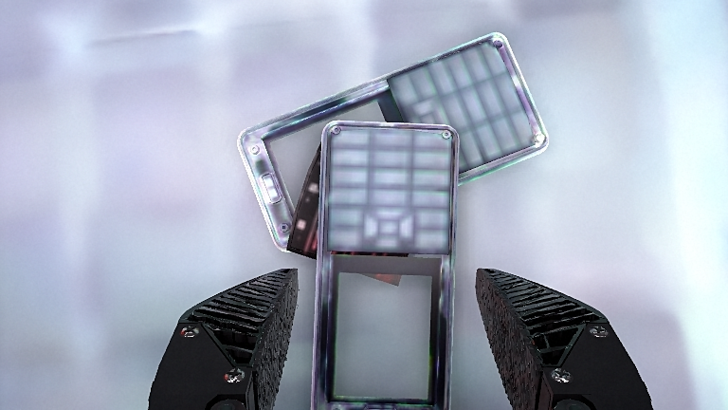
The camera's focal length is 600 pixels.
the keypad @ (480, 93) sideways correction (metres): right 0.042
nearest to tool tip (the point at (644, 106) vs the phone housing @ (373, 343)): phone housing @ (373, 343)
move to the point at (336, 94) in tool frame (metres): left 0.020 / up 0.054 / forward 0.058
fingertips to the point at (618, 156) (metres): 0.115
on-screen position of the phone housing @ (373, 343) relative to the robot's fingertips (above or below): below
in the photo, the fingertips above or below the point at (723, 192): below
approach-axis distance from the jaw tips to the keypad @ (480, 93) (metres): 0.059
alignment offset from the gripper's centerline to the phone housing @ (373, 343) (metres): left 0.005 / down 0.038
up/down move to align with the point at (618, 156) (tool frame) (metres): up 0.029
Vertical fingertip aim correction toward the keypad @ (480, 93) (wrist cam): up
